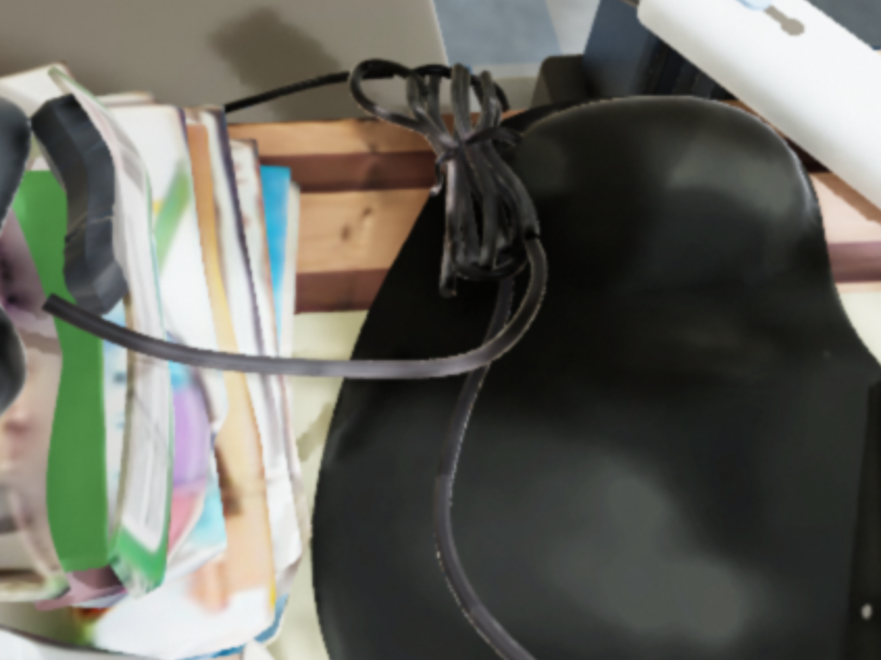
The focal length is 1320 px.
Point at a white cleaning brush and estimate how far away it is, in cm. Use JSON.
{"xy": [821, 84], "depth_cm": 38.7}
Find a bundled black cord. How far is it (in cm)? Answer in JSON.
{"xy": [477, 155], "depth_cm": 34.9}
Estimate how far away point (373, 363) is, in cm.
26.8
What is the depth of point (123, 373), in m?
0.294
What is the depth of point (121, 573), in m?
0.243
